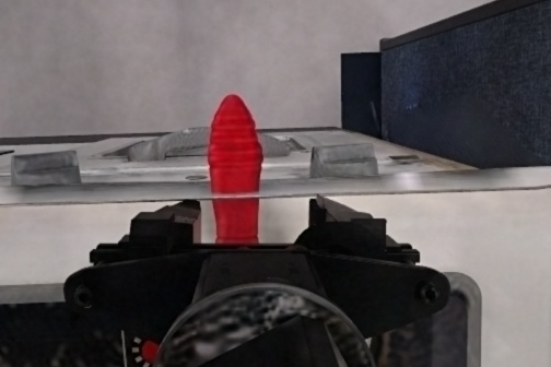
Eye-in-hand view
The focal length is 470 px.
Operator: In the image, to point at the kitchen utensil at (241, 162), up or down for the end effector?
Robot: up
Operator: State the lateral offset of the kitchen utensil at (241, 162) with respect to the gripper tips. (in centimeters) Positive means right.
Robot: -0.5
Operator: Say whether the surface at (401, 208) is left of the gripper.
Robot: No.
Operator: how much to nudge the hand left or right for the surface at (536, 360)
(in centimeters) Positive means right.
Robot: 14.2
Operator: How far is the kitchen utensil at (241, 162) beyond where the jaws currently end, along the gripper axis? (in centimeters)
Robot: 1.5
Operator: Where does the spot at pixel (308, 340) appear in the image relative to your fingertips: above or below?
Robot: Below.
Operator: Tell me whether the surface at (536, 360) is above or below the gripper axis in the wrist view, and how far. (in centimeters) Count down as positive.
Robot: 7.8
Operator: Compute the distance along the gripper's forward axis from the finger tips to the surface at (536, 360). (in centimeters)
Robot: 4.2
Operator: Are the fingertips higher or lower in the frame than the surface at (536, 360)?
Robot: Higher.
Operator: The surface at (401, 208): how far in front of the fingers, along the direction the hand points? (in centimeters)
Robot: 4.0
